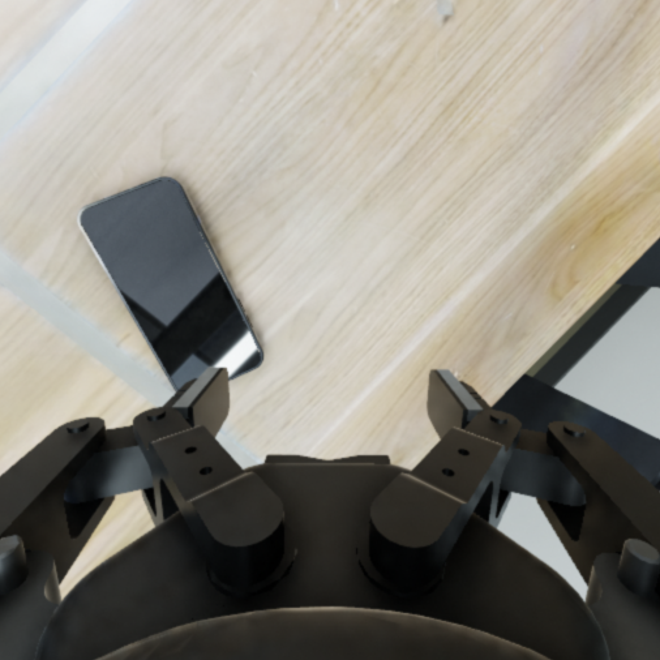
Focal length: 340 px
[request] How much farther from the viewer is the spot at pixel [341, 397] than the black phone at pixel [168, 313]?
(1) 88 millimeters
(2) 54 millimeters
[reply] (2)
[request] Work out which of the spot at pixel [394, 71] and the spot at pixel [385, 432] is closer to the camera.
(1) the spot at pixel [394, 71]
(2) the spot at pixel [385, 432]
[reply] (1)
[request] Where along the depth axis is the spot at pixel [578, 43], counting from the camera?
(1) 287 millimeters
(2) 183 millimeters
[reply] (1)
[request] distance from camera to the spot at pixel [313, 189]?
(1) 138 millimeters
(2) 569 millimeters
(3) 280 millimeters
(4) 1155 millimeters
[reply] (3)
[request] Please tell me the depth of the spot at pixel [613, 48] as seen from the camera.
(1) 163 millimeters
(2) 292 millimeters
[reply] (2)
[request] How far from the camera would you say the spot at pixel [515, 75] is?
(1) 284 millimeters
(2) 32 millimeters
(3) 67 millimeters
(4) 138 millimeters
[reply] (1)
